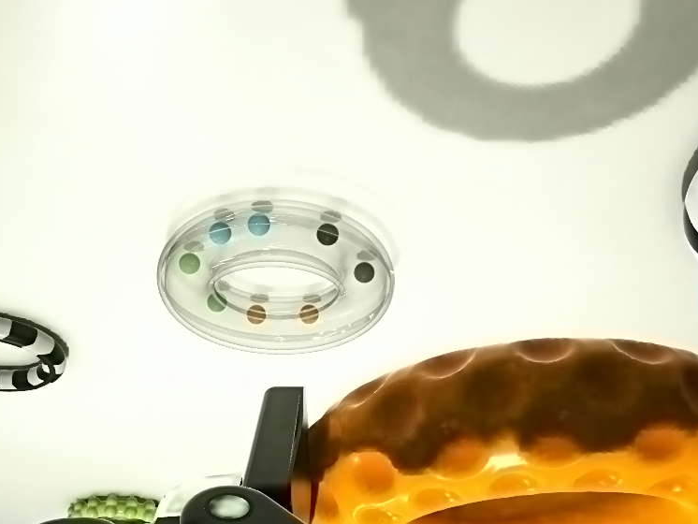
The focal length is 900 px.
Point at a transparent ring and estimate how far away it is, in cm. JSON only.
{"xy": [187, 269], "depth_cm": 29.7}
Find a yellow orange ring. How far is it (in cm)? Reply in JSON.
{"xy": [474, 484], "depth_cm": 13.0}
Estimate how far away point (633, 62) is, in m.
0.249
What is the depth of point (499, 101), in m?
0.262
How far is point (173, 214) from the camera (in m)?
0.308
